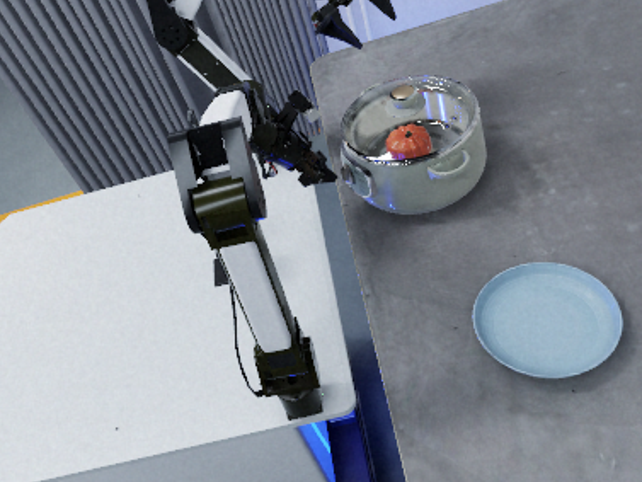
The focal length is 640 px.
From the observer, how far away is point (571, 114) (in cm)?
121.8

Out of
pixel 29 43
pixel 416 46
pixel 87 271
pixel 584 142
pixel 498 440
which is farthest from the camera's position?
pixel 29 43

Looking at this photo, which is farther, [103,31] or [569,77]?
[103,31]

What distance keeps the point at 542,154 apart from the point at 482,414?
1.723 ft

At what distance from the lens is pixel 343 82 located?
1.482 m

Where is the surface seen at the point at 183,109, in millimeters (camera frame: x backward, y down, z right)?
(-2397, -500, -526)

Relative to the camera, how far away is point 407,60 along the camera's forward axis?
147.5cm

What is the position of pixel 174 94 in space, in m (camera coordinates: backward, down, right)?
(-2.339, -0.545, -0.545)

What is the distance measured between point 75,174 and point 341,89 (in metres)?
1.481

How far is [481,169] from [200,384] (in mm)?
599

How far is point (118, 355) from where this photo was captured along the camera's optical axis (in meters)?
1.078

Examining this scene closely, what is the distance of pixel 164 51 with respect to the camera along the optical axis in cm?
220.9

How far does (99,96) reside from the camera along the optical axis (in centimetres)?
229.1

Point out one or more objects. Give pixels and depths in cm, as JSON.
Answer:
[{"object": "clear glass lid", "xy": [406, 104], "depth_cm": 106.9}, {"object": "blue plate", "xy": [581, 310], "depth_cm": 93.4}, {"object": "cooking pot", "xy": [445, 169], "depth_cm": 105.2}]

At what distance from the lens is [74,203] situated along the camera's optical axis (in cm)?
139.9

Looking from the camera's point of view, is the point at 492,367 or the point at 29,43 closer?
the point at 492,367

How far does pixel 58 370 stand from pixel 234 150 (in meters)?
0.620

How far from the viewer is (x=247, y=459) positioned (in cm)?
125.8
